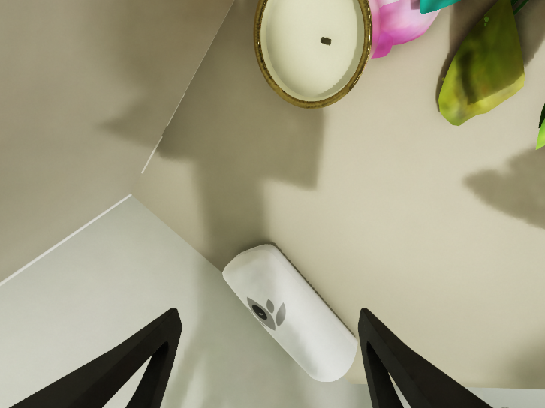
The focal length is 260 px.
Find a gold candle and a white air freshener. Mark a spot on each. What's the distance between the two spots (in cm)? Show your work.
Gold candle: pixel (314, 46), depth ≈ 11.9 cm
White air freshener: pixel (281, 285), depth ≈ 28.8 cm
Difference across the image ≈ 14.2 cm
Depth difference = 28.8 - 11.9 = 16.9 cm
Total distance = sqrt(difference across the image^2 + depth difference^2) = sqrt(14.2^2 + 16.9^2) = 22.1 cm
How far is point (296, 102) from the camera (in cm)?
12.9
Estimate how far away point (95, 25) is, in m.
0.102
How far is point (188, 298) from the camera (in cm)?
34.0
